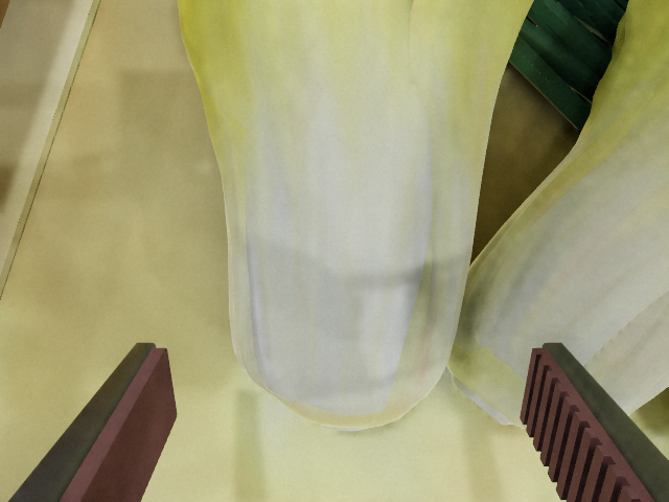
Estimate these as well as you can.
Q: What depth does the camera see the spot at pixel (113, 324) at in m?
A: 0.180
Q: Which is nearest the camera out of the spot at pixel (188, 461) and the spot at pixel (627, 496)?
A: spot at pixel (627, 496)
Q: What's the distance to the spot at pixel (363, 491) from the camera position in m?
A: 0.199
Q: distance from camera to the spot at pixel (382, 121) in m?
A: 0.115
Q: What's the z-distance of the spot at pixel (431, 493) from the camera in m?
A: 0.205
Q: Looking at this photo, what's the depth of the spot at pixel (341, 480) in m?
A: 0.197
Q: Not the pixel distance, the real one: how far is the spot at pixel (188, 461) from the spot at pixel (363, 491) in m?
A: 0.071
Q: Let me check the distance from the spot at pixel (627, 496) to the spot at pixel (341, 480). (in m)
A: 0.143
